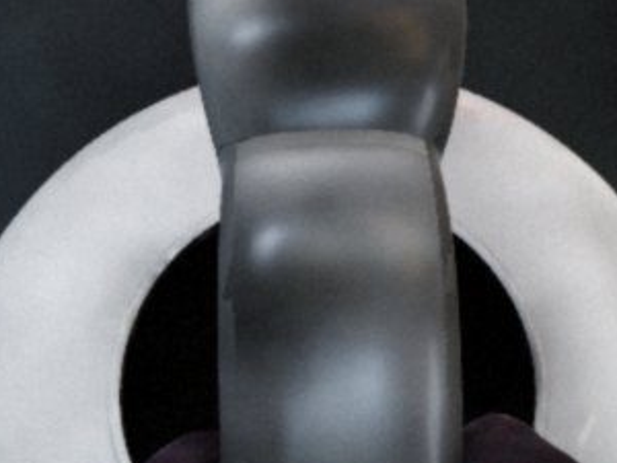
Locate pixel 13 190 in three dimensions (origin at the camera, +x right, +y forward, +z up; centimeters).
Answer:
(-7.5, 39.9, 1.0)

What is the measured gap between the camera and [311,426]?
0.143 m

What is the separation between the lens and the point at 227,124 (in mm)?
157

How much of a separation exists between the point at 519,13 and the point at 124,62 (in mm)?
103

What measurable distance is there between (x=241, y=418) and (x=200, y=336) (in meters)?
0.110

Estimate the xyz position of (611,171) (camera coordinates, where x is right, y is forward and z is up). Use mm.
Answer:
(77, 393, 15)

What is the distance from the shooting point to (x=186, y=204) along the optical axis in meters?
0.206

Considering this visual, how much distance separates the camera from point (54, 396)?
0.659ft

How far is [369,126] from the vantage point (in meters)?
0.155

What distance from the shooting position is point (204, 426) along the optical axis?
0.249m

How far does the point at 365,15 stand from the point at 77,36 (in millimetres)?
263

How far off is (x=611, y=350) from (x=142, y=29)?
231mm

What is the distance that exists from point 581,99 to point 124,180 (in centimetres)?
21.0

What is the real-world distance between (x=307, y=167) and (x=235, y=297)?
0.014 m

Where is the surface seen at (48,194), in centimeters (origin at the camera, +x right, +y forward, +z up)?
(-3.7, 22.4, 0.5)

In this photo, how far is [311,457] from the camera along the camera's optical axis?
14.4 centimetres

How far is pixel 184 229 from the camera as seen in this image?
0.204 m

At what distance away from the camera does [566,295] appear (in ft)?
0.667
